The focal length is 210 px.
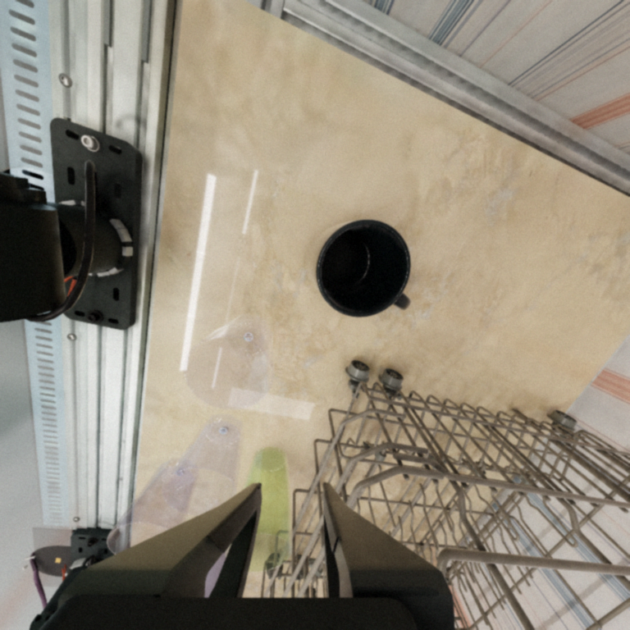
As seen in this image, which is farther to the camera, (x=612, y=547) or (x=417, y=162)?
(x=612, y=547)

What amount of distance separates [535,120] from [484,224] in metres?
0.15

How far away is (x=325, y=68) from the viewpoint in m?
0.20

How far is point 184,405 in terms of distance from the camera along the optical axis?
311 mm

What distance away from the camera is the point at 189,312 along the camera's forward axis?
0.27 meters

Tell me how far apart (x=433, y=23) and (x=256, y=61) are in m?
0.20

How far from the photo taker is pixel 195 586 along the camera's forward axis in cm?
5.5

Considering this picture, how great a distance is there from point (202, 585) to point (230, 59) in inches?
13.48

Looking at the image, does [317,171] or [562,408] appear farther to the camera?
[562,408]

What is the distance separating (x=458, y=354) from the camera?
0.33m

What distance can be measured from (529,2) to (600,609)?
78.9cm

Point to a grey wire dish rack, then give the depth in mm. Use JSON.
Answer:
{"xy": [492, 559], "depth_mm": 133}

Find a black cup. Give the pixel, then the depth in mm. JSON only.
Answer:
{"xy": [340, 262], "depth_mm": 258}

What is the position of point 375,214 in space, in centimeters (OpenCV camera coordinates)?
(7.1, -11.9, 25.0)

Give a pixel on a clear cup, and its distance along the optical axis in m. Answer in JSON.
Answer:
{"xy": [233, 360], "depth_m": 0.270}

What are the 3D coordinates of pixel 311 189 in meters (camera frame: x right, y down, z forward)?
(-0.004, -0.140, 0.236)

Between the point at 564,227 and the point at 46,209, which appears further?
the point at 564,227

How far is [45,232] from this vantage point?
0.13m

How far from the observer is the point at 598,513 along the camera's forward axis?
1.151 ft

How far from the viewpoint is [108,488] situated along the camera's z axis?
35.1 centimetres
